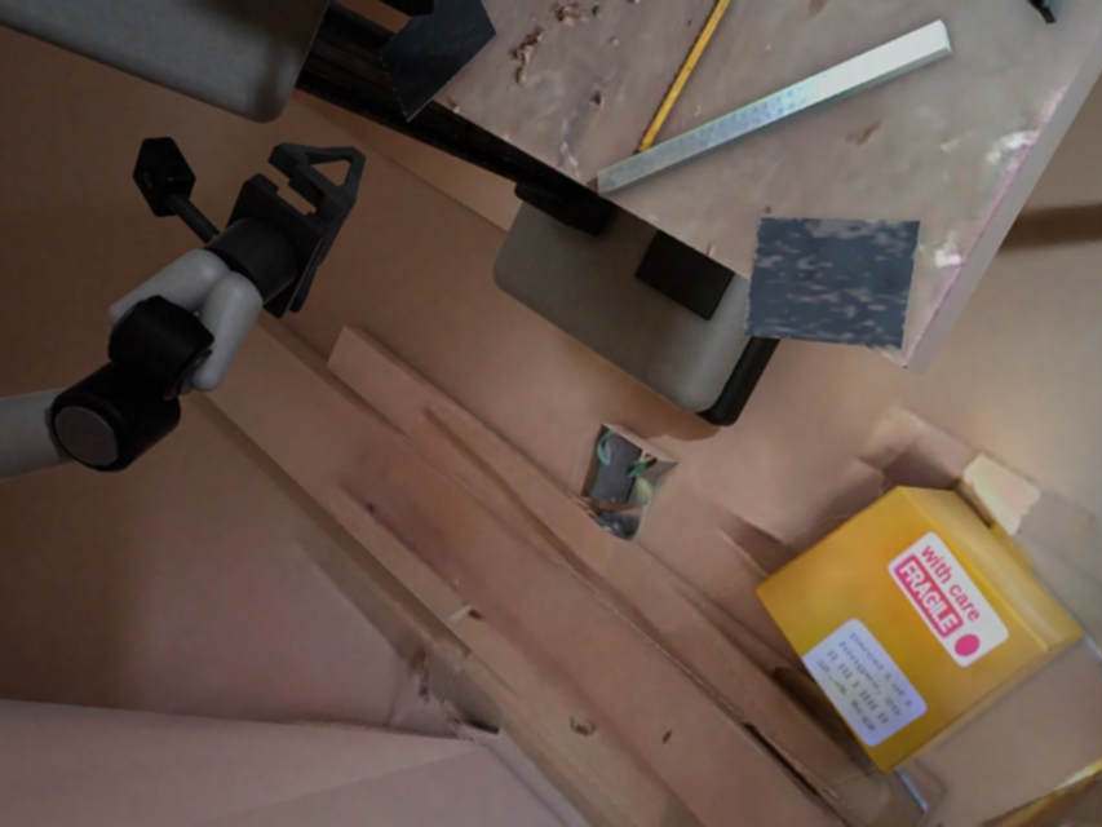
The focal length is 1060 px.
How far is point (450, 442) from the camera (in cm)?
196.2
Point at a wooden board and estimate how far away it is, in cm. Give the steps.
Location: (704, 649)
Endpoints: (611, 604), (650, 554)
Apparent size = sqrt((650 - 611)^2 + (604 - 554)^2) = 63 px
Real size ≈ 10.4 cm
Distance = focal length * real size / apparent size = 1060 * 10.4 / 63 = 175.0 cm
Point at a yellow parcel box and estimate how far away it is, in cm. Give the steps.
Location: (876, 597)
Endpoints: (850, 518), (986, 709)
Apparent size = sqrt((986 - 850)^2 + (709 - 518)^2) = 234 px
Real size ≈ 27.9 cm
Distance = focal length * real size / apparent size = 1060 * 27.9 / 234 = 126.4 cm
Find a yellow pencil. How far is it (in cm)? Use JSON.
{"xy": [722, 4], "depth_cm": 85.2}
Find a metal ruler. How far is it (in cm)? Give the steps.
Location: (801, 101)
Endpoints: (598, 185), (946, 36)
Apparent size = sqrt((946 - 598)^2 + (185 - 36)^2) = 379 px
Real size ≈ 30.0 cm
Distance = focal length * real size / apparent size = 1060 * 30.0 / 379 = 83.9 cm
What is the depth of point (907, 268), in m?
0.76
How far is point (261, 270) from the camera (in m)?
0.75
